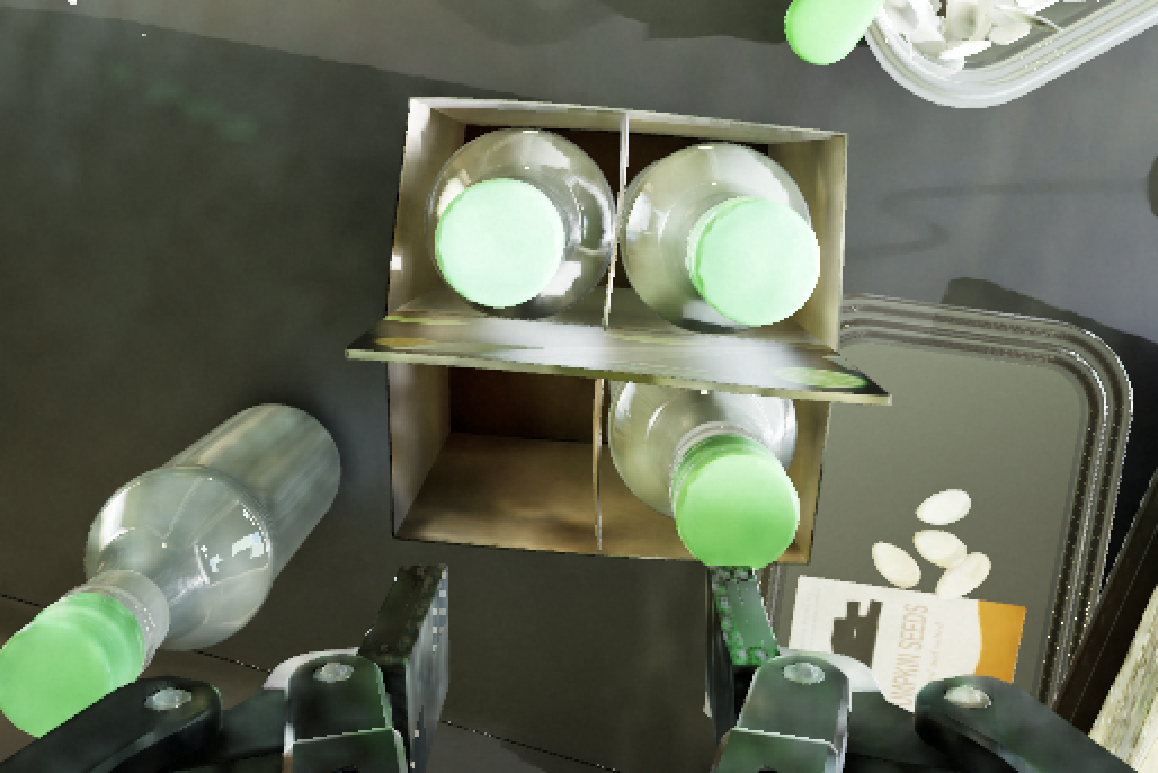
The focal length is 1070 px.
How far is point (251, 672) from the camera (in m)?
0.39
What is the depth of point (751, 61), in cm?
37.4
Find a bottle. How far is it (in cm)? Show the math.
Position in the image: (190, 539)
Edges: (148, 471), (272, 587)
Span in pixels = sqrt((272 - 148)^2 + (587 - 471)^2) = 170 px
Physical span ≈ 4.6 cm
Distance = focal length * physical span / span in pixels = 1070 * 4.6 / 170 = 29.0 cm
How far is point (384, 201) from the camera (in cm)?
37.8
